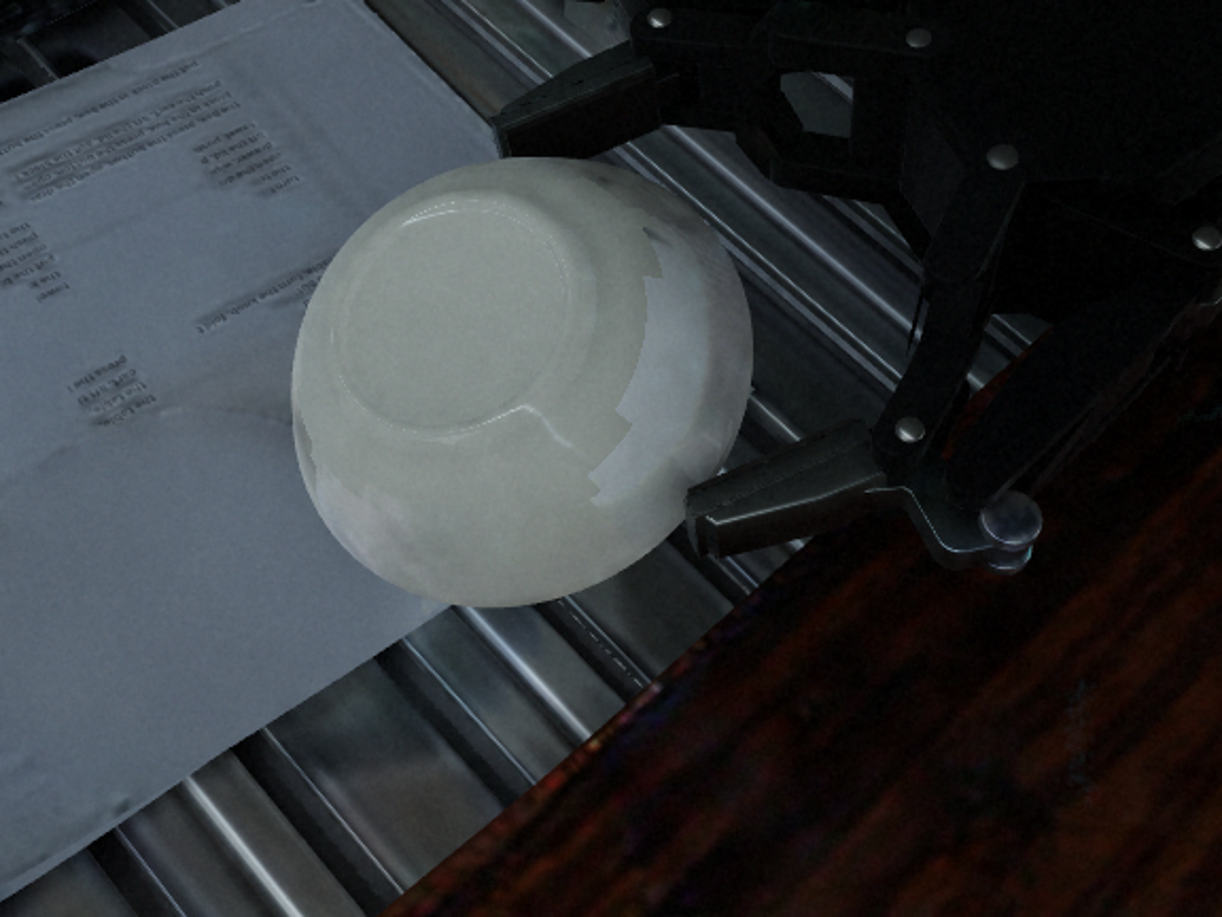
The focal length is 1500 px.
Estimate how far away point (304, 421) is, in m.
0.298
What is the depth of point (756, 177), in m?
0.466
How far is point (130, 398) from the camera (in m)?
0.400
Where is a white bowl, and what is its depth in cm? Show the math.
Pixel: (482, 423)
Opposite edges: (293, 382), (751, 382)
Apparent size = 751 − 293 = 458 px
Physical size ≈ 8.9 cm
Depth = focal length × physical size ÷ apparent size = 1500 × 8.9 ÷ 458 = 29.1 cm
